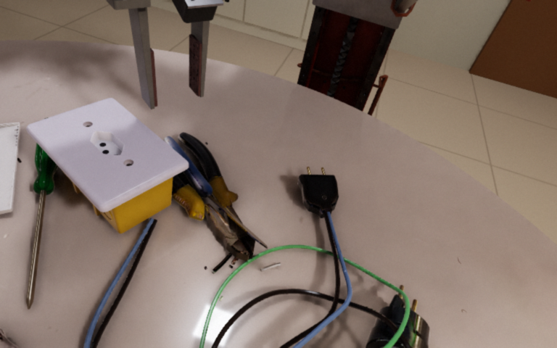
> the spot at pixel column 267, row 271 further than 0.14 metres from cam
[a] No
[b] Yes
b
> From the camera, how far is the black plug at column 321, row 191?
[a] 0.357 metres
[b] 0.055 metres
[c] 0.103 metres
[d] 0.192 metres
a
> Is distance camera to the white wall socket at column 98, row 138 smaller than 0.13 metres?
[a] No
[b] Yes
a
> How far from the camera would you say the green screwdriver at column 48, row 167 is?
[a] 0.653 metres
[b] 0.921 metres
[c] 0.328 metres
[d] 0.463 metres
c
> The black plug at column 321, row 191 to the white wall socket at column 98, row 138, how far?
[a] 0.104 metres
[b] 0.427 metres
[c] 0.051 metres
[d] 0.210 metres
d
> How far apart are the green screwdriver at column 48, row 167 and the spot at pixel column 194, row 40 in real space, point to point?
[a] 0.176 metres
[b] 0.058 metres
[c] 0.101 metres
a
